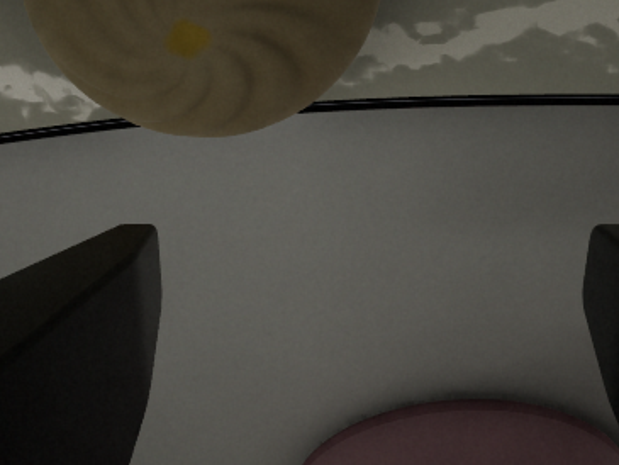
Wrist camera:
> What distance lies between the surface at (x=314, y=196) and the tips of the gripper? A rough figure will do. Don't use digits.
Fourteen centimetres
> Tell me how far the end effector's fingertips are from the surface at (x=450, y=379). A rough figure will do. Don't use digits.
Twenty centimetres
